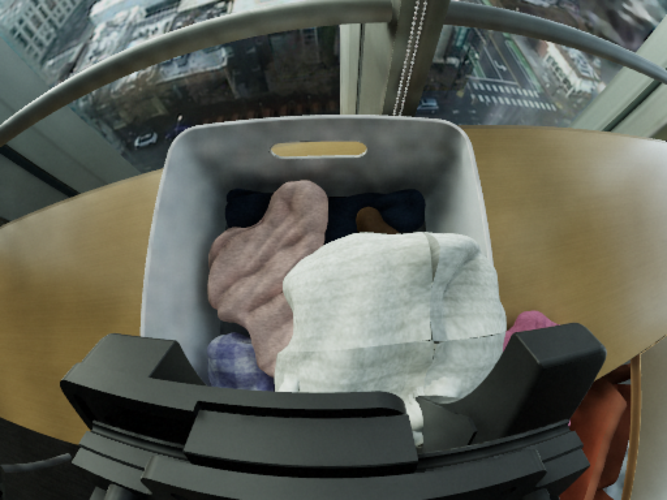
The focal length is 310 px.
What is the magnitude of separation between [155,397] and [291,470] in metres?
0.02

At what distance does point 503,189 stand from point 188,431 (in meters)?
0.48

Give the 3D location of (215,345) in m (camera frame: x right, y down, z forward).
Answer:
(-0.117, 0.095, 0.278)

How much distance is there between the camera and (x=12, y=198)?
1.583ft

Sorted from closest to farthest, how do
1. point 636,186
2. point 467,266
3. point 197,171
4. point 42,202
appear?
point 467,266
point 197,171
point 636,186
point 42,202

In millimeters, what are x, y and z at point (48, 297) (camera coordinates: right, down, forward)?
(-518, 86, 380)

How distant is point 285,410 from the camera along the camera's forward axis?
0.118 ft

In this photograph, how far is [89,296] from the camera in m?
0.38

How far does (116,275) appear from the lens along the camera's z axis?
1.276 ft

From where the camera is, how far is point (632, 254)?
38.0 cm

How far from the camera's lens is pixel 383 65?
15.42 inches

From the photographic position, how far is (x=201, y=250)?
325 mm

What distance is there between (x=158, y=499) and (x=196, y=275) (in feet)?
1.02

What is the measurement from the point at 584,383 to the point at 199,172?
1.180ft

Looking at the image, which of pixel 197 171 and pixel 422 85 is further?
pixel 422 85

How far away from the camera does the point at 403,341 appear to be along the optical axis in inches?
4.51

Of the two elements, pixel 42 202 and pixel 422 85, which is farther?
pixel 42 202

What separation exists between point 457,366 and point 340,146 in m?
0.38

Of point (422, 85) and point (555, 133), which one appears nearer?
point (422, 85)

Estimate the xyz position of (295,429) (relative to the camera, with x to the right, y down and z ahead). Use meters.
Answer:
(-0.005, 0.023, 0.034)

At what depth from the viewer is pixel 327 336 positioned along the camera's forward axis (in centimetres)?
11.9

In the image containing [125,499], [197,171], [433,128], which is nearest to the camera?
[125,499]

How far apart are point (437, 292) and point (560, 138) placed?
55.1cm
